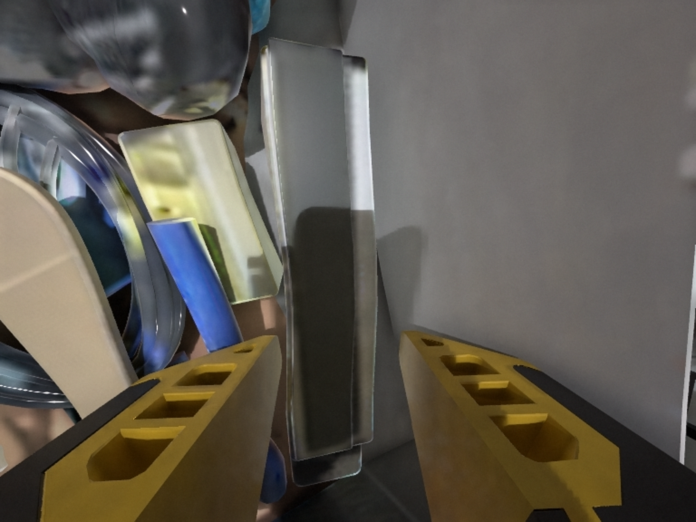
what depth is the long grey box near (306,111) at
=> 2.9 inches
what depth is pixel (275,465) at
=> 4.6 inches
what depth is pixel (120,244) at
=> 3.7 inches
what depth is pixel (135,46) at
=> 2.4 inches
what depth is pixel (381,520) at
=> 4.8 inches
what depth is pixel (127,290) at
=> 4.1 inches
